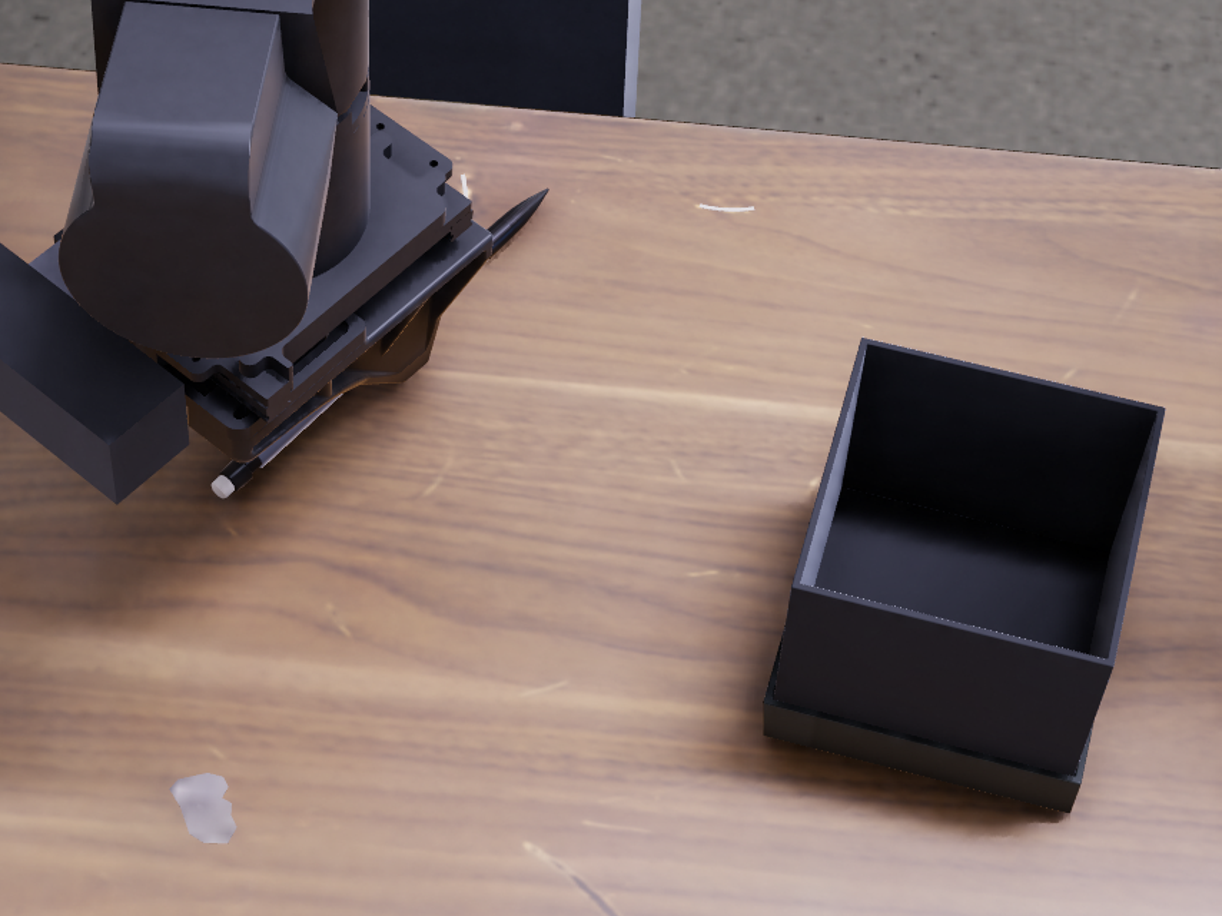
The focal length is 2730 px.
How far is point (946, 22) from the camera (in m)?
2.086
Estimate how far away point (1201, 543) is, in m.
0.794
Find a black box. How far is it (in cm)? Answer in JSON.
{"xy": [950, 515], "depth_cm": 79.3}
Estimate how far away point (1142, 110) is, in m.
2.035
